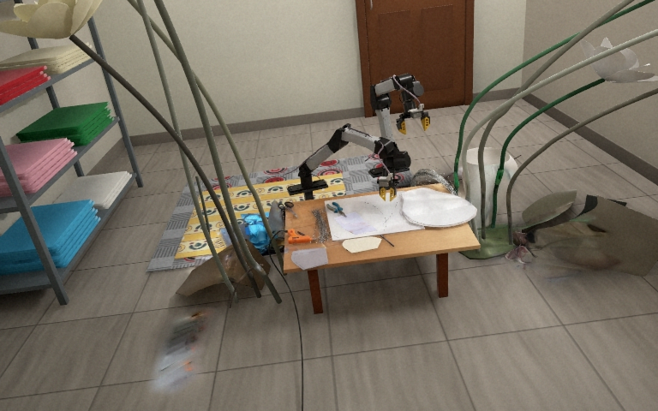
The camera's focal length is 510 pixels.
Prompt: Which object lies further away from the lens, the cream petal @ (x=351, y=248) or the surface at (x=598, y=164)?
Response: The surface at (x=598, y=164)

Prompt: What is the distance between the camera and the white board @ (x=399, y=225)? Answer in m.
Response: 2.23m

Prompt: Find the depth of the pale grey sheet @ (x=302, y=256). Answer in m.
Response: 2.10m

